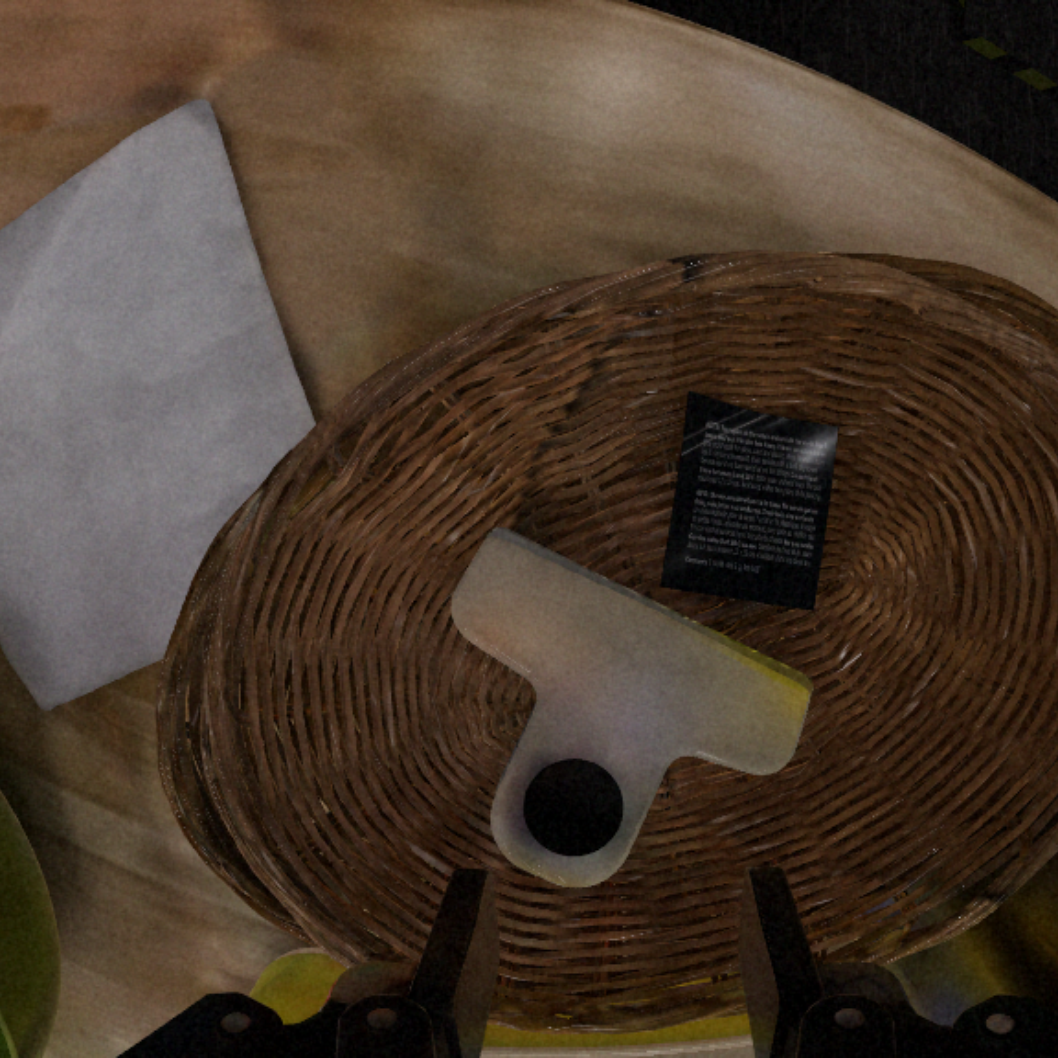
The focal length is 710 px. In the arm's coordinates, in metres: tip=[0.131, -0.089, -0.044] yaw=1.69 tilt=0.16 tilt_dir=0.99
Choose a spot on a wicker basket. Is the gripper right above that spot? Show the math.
Wicker basket: pixel (847, 553)
Where the gripper would land: (605, 844)
Gap right in the picture ≈ 0.070 m
Gap up in the picture ≈ 0.050 m
Picture right, in the arm's axes = (cos(yaw), sin(yaw)) = (cos(1.69), sin(1.69)) = (-0.119, 0.993)
Picture up, in the arm's axes = (-sin(yaw), cos(yaw)) = (-0.993, -0.119)
Move = gap right × picture right + gap up × picture up = 0.070 × (-0.119, 0.993) + 0.050 × (-0.993, -0.119) = (-0.058, 0.064) m
Target = tip + move = (0.131, -0.089) + (-0.058, 0.064) = (0.073, -0.025) m
Length of the move = √((-0.058)² + 0.064²) = 0.086 m
Lined up (within 0.02 m)? 0.086 ≥ 0.02, so no
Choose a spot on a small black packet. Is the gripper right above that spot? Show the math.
Small black packet: pixel (741, 491)
Where the gripper would land: (605, 844)
Gap right in the picture ≈ 0.037 m
Gap up in the picture ≈ 0.068 m
Picture right, in the arm's axes = (cos(yaw), sin(yaw)) = (cos(1.69), sin(1.69)) = (-0.119, 0.993)
Picture up, in the arm's axes = (-sin(yaw), cos(yaw)) = (-0.993, -0.119)
Move = gap right × picture right + gap up × picture up = 0.037 × (-0.119, 0.993) + 0.068 × (-0.993, -0.119) = (-0.072, 0.029) m
Target = tip + move = (0.131, -0.089) + (-0.072, 0.029) = (0.059, -0.060) m
Length of the move = √((-0.072)² + 0.029²) = 0.078 m
Lined up (within 0.02 m)? 0.078 ≥ 0.02, so no
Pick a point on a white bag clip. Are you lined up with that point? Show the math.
White bag clip: pixel (610, 640)
Where the gripper would land: (605, 844)
Gap right in the picture ≈ 0.004 m
Gap up in the picture ≈ 0.037 m
Picture right, in the arm's axes = (cos(yaw), sin(yaw)) = (cos(1.69), sin(1.69)) = (-0.119, 0.993)
Picture up, in the arm's axes = (-sin(yaw), cos(yaw)) = (-0.993, -0.119)
Move = gap right × picture right + gap up × picture up = 0.004 × (-0.119, 0.993) + 0.037 × (-0.993, -0.119) = (-0.037, 0.000) m
Target = tip + move = (0.131, -0.089) + (-0.037, 0.000) = (0.094, -0.089) m
Length of the move = √((-0.037)² + 0.000²) = 0.037 m
Lined up (within 0.02 m)? 0.037 ≥ 0.02, so no
